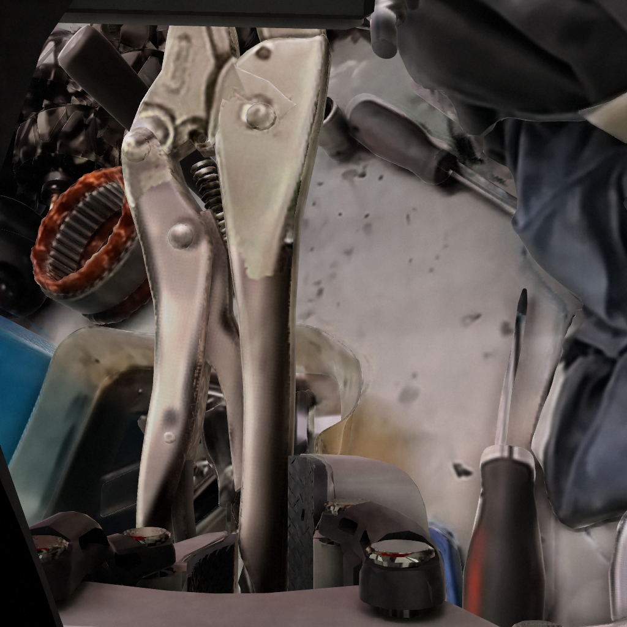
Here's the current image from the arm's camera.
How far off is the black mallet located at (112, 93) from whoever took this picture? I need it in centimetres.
41.8 cm or so.
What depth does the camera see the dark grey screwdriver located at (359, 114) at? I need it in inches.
About 19.2 in from the camera.
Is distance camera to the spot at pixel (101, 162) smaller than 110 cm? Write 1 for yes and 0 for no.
1
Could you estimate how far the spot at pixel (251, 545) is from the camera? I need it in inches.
Close to 5.8 in.
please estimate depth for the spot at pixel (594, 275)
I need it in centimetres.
It's 33.2 cm away.
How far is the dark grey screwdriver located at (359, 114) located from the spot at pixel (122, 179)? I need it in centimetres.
Looks like 20.9 cm.
